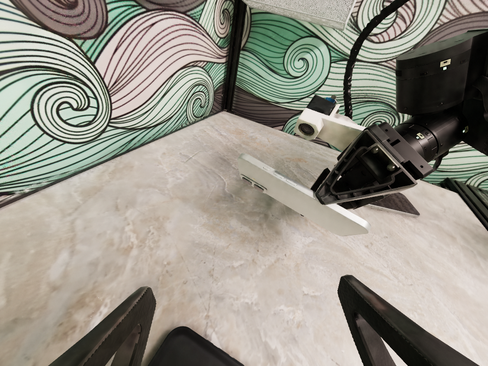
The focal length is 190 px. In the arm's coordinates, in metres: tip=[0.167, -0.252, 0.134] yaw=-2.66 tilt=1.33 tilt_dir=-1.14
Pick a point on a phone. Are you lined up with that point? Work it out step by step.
Phone: at (340, 224)
Where the gripper would land if it went straight down: (220, 349)
Gap right in the picture ≈ 0.110 m
Gap up in the picture ≈ 0.083 m
Picture right, in the arm's axes = (cos(yaw), sin(yaw)) = (cos(-2.66), sin(-2.66)) = (-0.886, -0.463)
Picture up, in the arm's axes = (-sin(yaw), cos(yaw)) = (0.463, -0.886)
Move = gap right * picture right + gap up * picture up = 0.110 * (-0.886, -0.463) + 0.083 * (0.463, -0.886) = (-0.059, -0.124) m
Target = tip + move = (0.167, -0.252) + (-0.059, -0.124) = (0.108, -0.376) m
Length of the move = sqrt((-0.059)^2 + (-0.124)^2) = 0.137 m
Lined up (within 0.02 m)? 0.137 >= 0.02, so no
